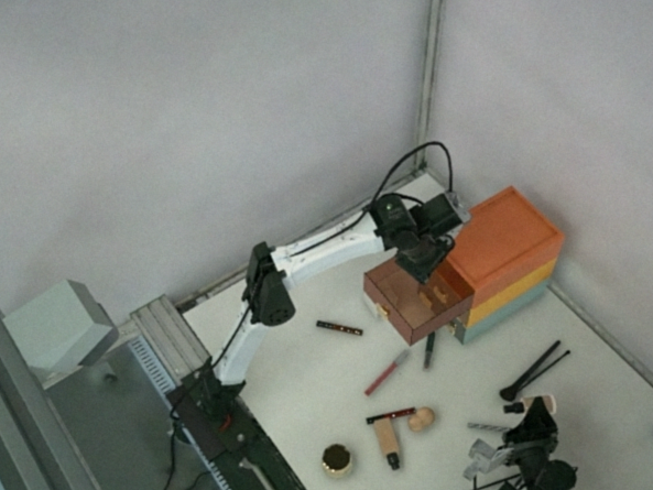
Going by depth from the camera, is the spot at pixel 430,73 the nearer one relative to the spot at pixel 461,471? Yes or no?
Answer:
no
Depth estimate for the black powder brush @ 510,393, please. Measure in metres.
Answer:
1.64 metres
How far is the black powder brush @ 510,393 located from the beige foundation bottle @ 385,448 (metres)?
Answer:
0.29 metres
how far the spot at pixel 430,73 from the spot at pixel 463,387
Measure in metres.
Answer:
0.70 metres
From where this photo was taken, how far away is the spot at pixel 508,251 (metres)?
Answer:
1.61 metres
